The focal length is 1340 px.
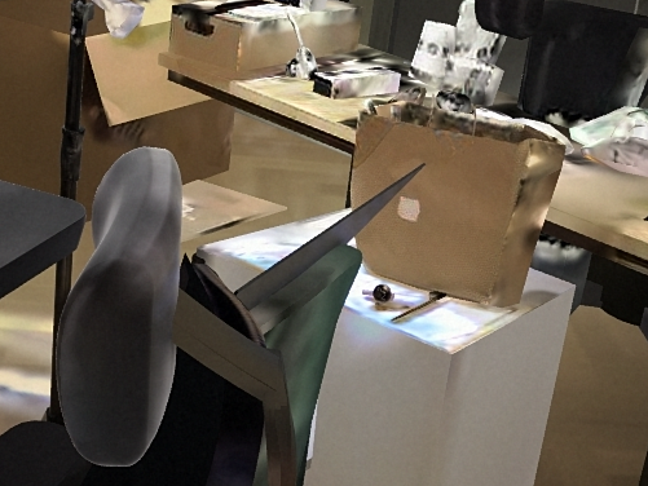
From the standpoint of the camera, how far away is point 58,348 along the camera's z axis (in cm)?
78.9

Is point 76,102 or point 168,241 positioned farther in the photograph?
point 76,102

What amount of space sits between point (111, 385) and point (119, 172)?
0.214 meters

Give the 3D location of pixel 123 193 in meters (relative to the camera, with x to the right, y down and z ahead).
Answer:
(-0.134, -0.033, 0.894)

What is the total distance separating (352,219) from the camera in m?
1.409

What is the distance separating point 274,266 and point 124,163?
11.58 inches

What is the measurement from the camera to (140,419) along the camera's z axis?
0.807m

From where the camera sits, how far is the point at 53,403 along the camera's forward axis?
2.199m

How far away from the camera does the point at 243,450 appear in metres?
0.891

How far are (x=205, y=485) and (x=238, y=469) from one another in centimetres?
2.6

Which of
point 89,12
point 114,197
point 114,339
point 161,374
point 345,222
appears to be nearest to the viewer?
point 114,339

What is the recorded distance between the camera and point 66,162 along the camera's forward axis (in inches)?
79.68

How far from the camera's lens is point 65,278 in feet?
6.913

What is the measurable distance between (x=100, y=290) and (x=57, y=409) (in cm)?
148.6

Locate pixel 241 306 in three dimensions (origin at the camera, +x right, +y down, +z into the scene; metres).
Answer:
(-0.068, 0.053, 1.097)

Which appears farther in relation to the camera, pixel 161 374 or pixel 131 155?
pixel 131 155

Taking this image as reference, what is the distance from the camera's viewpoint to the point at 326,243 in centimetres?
141.4

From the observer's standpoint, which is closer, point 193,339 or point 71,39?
point 193,339

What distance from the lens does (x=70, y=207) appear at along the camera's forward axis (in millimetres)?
1876

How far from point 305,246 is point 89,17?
0.820 meters

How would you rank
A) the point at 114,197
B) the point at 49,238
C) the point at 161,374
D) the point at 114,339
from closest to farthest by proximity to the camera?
1. the point at 114,339
2. the point at 161,374
3. the point at 114,197
4. the point at 49,238

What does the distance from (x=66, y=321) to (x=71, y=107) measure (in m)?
1.258

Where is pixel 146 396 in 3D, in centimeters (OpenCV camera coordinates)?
(-10.7, 9.3, 80.7)
